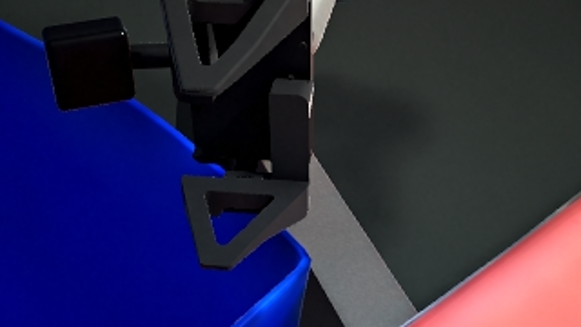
I'd like to know how much farther the spot at (552, 313) is than the spot at (293, 111) from where the camera is. Don't use digits.
Answer: one hundred eighty-six millimetres
What's the depth to the spot at (60, 77)? Don't use digits.
Answer: four hundred thirty-six millimetres
quick check: the spot at (2, 77) or the spot at (120, 24) closer to cam?
Answer: the spot at (120, 24)
The spot at (182, 77) is less than 700 millimetres from camera, true?
Answer: yes
Distance between the spot at (552, 313) and the spot at (182, 77) please
Don't use digits.
Answer: three hundred eighty-three millimetres
Report the depth value at the spot at (109, 69). Don't use digits.
Answer: four hundred forty-two millimetres
